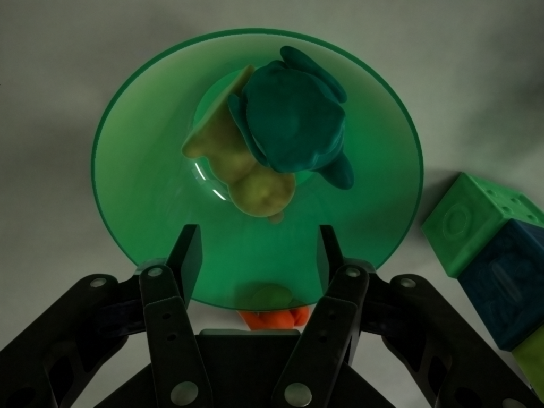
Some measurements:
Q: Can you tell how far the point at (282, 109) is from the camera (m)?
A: 0.163m
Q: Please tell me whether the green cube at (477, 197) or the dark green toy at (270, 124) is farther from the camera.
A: the green cube
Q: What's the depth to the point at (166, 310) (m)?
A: 0.104m
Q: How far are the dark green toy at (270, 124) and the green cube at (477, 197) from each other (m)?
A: 0.153m
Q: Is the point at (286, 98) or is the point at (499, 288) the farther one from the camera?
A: the point at (499, 288)
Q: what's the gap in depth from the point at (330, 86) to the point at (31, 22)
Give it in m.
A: 0.029m
